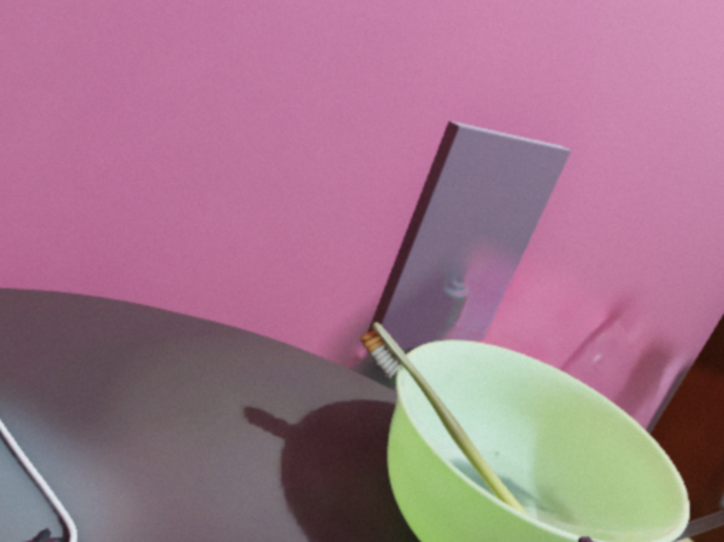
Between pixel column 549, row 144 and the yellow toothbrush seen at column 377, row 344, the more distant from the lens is pixel column 549, row 144.
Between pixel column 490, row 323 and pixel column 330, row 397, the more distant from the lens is pixel column 490, row 323.
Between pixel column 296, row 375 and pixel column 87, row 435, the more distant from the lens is pixel column 296, row 375.
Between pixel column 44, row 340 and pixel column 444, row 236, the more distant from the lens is pixel column 444, row 236.
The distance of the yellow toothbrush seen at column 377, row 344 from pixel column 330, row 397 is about 5.0 inches.
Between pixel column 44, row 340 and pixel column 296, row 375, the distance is 7.6 inches.
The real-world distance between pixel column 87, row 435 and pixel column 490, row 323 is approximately 27.6 inches.
